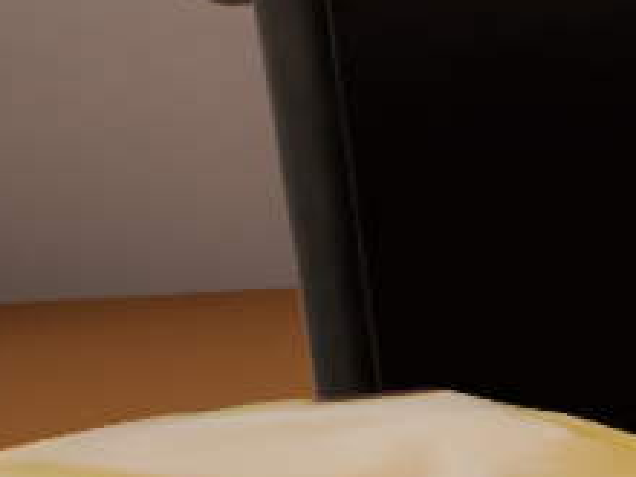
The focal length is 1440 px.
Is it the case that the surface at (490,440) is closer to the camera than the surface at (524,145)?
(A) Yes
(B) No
(A)
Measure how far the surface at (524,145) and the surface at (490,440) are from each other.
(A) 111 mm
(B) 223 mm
(B)
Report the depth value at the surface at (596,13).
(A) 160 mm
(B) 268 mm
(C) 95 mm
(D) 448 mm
(D)
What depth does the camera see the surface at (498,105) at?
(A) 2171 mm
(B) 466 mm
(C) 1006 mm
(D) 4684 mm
(B)
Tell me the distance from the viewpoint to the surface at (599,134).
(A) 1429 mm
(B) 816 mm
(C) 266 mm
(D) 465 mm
(D)
